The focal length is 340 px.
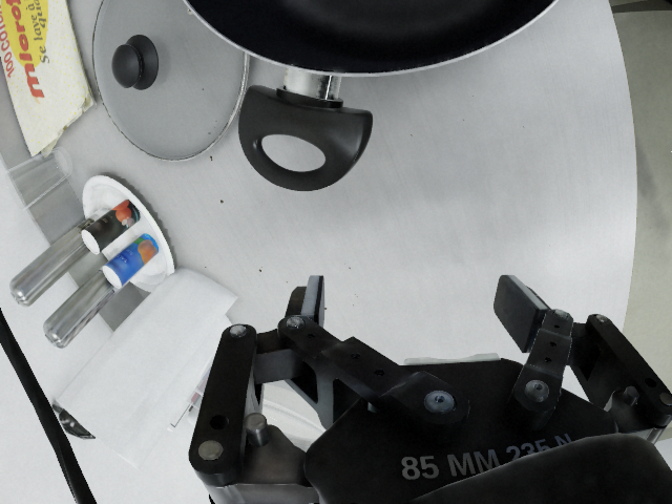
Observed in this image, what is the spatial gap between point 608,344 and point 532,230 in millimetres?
212

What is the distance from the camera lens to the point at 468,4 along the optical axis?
0.186 metres

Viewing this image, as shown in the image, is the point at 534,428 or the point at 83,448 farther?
the point at 83,448

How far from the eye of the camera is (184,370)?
43.7 centimetres

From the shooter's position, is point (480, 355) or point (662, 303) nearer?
point (480, 355)

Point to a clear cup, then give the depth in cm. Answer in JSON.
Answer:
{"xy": [24, 187], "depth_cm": 36.6}

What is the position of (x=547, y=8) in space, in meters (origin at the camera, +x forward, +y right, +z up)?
(0.102, 0.093, 0.107)

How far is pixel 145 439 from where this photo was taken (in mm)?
356

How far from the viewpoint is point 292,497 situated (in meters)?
0.064

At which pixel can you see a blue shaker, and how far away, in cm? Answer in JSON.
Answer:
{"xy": [128, 257], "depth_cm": 43.2}

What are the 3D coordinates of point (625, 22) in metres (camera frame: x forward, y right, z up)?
(0.628, 0.936, 0.742)

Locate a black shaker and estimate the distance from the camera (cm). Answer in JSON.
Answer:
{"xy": [126, 212], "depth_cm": 42.9}

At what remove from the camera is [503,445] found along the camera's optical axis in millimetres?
63

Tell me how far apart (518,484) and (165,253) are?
1.674 ft

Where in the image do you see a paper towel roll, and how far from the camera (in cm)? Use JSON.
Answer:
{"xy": [173, 343], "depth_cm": 39.4}

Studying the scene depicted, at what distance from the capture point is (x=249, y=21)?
0.619 ft

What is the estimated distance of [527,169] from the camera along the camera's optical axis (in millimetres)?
248

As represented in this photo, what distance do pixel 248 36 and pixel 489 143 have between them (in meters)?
0.199

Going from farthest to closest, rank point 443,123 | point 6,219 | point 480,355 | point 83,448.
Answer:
point 83,448 → point 6,219 → point 443,123 → point 480,355

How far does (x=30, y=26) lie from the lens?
304 mm

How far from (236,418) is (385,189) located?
0.264 metres

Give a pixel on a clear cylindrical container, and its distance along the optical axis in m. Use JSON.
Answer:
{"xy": [85, 310], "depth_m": 0.396}
